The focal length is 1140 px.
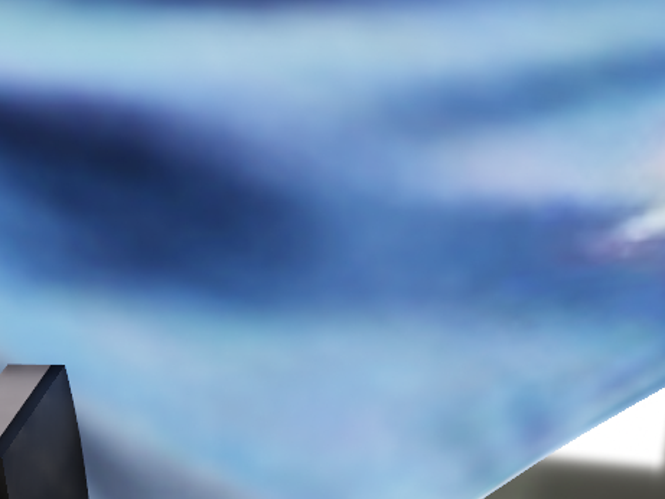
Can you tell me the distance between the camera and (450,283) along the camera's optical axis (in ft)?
0.418

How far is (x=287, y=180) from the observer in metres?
0.116

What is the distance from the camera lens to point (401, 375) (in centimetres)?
13.5

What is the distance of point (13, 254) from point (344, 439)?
0.044 meters

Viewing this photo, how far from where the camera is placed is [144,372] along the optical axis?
5.25 inches

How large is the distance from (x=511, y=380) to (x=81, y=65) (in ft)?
0.211

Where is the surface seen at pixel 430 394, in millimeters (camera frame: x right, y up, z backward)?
(12, -18, -138)

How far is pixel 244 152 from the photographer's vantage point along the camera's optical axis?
113mm

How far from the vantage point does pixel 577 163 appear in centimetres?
11.4

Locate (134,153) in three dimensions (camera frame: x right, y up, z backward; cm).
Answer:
(-1.9, 0.9, -11.4)

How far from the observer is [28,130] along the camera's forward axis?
0.113 m

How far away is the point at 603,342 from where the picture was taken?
0.139 m

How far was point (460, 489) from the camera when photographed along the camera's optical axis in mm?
147

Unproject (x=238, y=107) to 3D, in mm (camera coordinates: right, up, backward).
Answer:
(-9, 13, -109)
